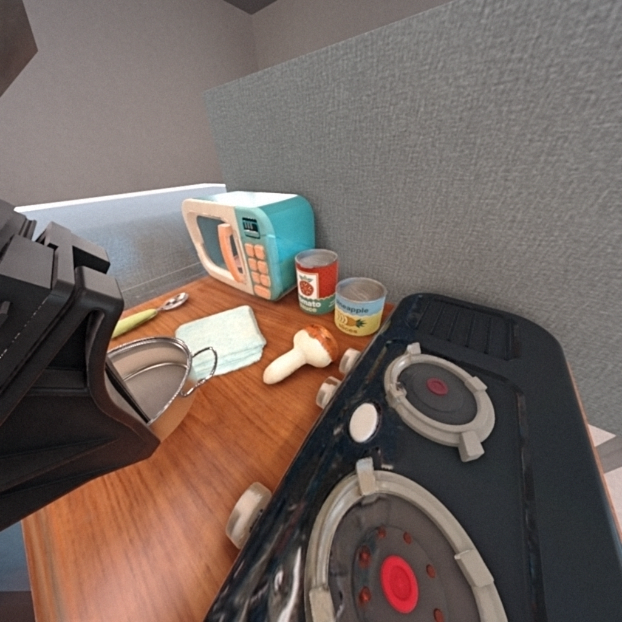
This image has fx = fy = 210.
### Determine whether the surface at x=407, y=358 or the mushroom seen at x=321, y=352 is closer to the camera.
surface at x=407, y=358

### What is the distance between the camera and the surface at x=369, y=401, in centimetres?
16.5

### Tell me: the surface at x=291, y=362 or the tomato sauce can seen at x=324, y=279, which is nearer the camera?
surface at x=291, y=362

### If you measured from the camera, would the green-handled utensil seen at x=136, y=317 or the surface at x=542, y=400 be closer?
surface at x=542, y=400

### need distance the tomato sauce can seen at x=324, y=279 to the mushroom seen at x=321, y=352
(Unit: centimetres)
11.4

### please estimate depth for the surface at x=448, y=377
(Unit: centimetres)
17.5

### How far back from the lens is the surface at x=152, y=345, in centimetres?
18.2

